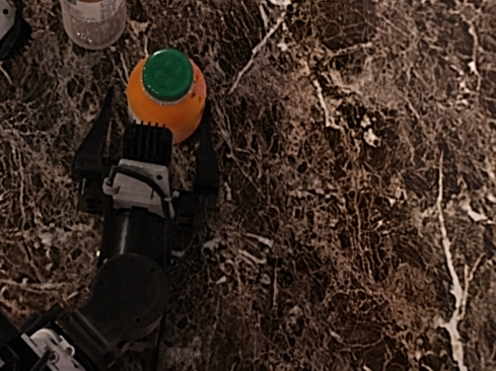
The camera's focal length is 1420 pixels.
**Question:** Find the true width of the green bottle cap located at (173,67). Report lengths in cm.
**Answer:** 4.0cm

